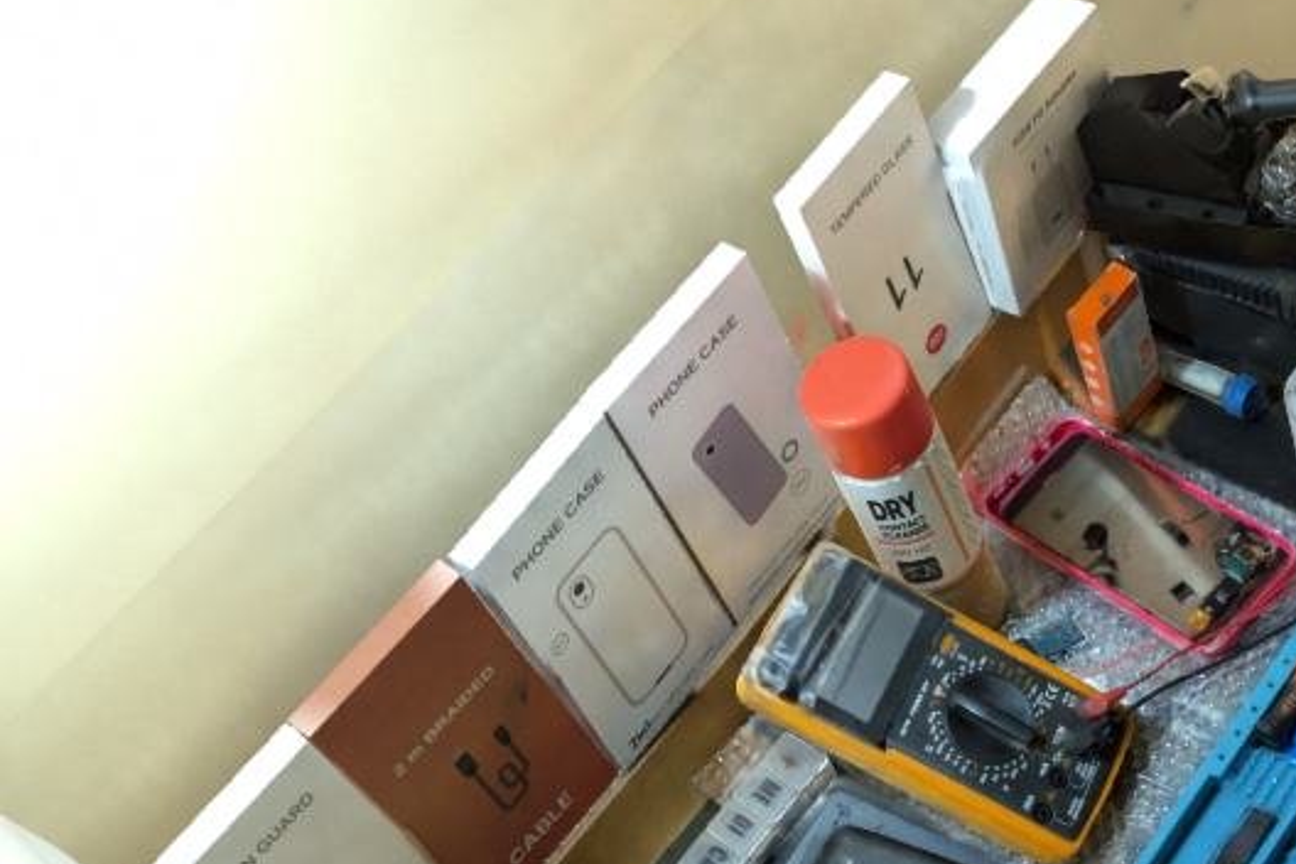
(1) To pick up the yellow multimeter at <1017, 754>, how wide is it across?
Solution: The yellow multimeter at <1017, 754>: about 9.0 centimetres.
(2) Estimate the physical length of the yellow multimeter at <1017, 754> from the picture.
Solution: Maybe 18.3 centimetres.
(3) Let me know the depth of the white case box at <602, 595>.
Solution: Roughly 96.5 centimetres.
